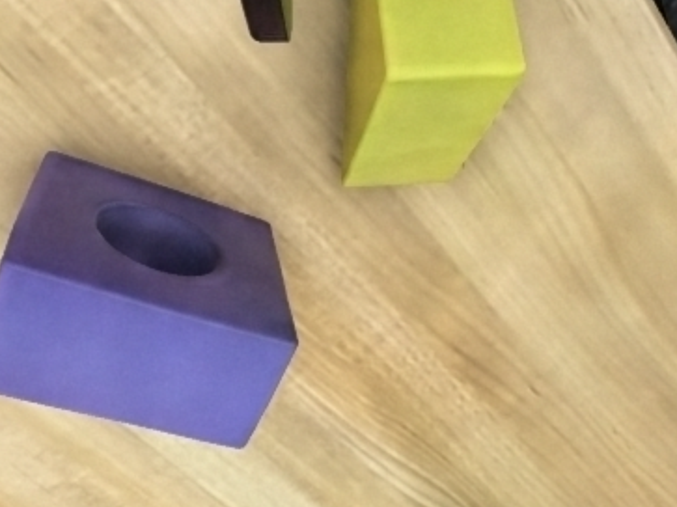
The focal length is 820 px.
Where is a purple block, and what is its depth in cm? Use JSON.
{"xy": [155, 265], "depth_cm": 25.5}
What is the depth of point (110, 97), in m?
0.25
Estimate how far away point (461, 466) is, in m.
0.34
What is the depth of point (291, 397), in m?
0.31
